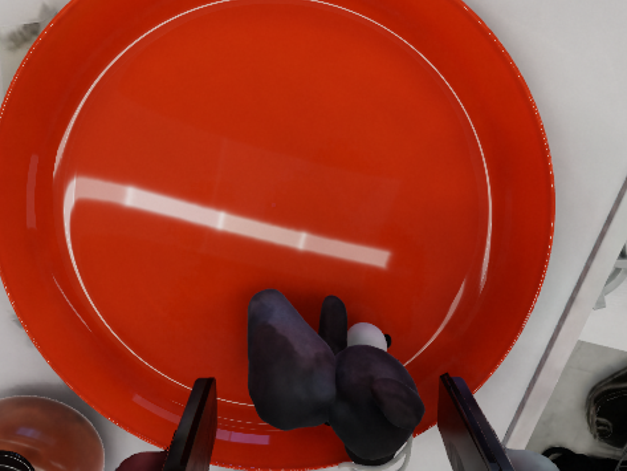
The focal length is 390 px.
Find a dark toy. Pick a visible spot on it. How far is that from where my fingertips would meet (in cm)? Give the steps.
Where the fingertips would meet: at (326, 383), depth ≈ 14.2 cm
Dark toy: at (355, 380), depth ≈ 12.2 cm
Forward = object depth - fingertip depth = 12.2 - 14.2 = -2.0 cm
Right of the fingertips ≈ 0.8 cm
Down from the fingertips ≈ -1.0 cm
Straight-line distance = sqrt(forward^2 + right^2 + down^2) = sqrt((-2.0)^2 + 0.8^2 + (-1.0)^2) = 2.4 cm
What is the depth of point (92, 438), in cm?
16.1
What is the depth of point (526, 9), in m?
0.131
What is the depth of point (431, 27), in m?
0.124
